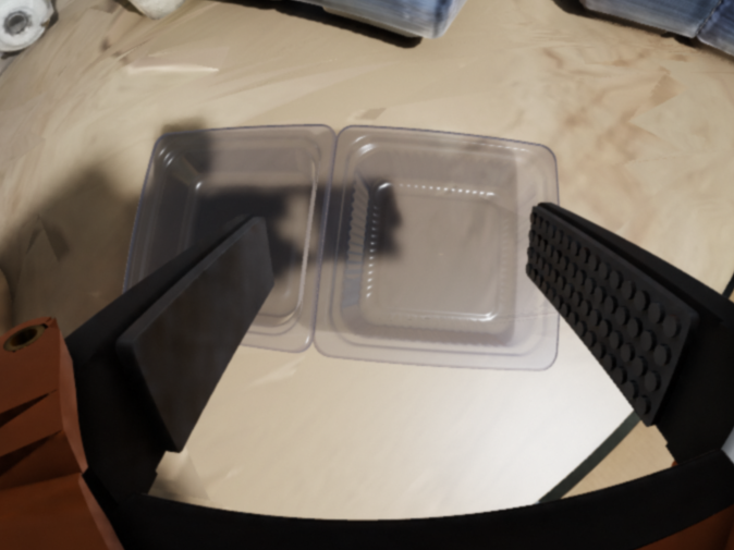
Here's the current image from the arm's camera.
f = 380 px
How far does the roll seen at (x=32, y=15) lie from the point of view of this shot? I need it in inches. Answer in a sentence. The roll seen at (x=32, y=15) is at a depth of 8.9 inches.
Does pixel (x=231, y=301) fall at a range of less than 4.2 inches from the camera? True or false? True
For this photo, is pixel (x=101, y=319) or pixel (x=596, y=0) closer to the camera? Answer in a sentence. Comparing how far pixel (x=101, y=319) and pixel (x=596, y=0) are from the camera, the nearer is pixel (x=101, y=319).
